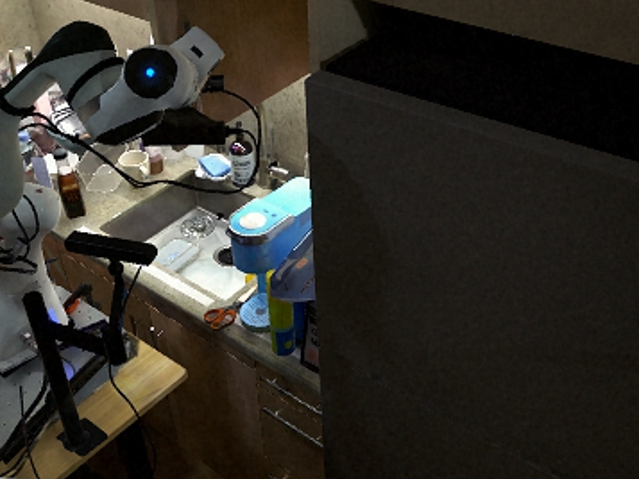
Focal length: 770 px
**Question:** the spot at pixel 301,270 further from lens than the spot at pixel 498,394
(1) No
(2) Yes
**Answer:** 2

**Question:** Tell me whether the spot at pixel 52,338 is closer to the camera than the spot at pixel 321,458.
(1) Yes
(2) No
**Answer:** 1

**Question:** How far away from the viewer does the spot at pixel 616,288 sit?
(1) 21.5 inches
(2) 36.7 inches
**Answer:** 2

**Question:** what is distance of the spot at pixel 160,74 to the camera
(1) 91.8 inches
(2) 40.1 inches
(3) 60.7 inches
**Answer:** 2

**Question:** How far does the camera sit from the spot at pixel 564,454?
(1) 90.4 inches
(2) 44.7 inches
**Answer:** 2

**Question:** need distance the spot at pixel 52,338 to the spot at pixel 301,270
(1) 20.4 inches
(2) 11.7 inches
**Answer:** 1

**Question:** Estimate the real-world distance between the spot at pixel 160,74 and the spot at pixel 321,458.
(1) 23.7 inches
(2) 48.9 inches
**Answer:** 2

